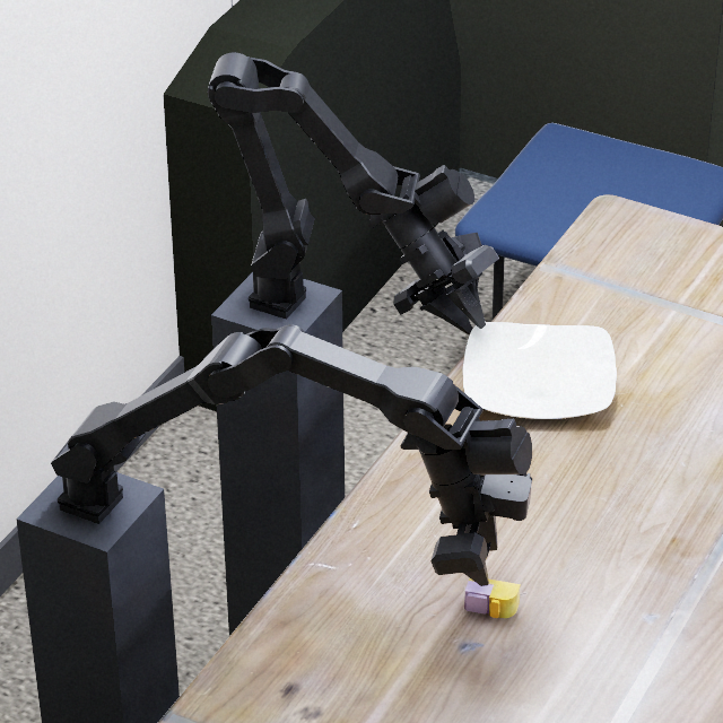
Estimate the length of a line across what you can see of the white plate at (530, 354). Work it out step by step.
Real size ≈ 21.3 cm
Edges: (463, 368), (616, 374)
Size in the image = √((616 − 463)² + (374 − 368)²) = 153 px
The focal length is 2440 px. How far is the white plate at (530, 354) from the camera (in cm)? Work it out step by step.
Depth = focal length × real size / size in the image = 2440 × 21.3 / 153 = 339.7 cm
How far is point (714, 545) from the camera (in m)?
3.132
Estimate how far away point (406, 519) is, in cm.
317.5
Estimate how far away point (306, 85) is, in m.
3.329
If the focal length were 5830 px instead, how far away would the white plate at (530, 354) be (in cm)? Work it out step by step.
Depth = focal length × real size / size in the image = 5830 × 21.3 / 153 = 811.6 cm
